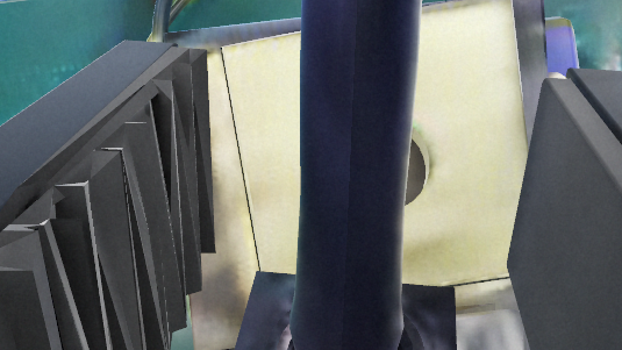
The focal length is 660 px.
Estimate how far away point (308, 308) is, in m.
0.099
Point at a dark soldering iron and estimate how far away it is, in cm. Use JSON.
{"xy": [355, 218], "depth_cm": 8.6}
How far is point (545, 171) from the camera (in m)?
0.074
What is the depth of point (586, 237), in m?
0.059
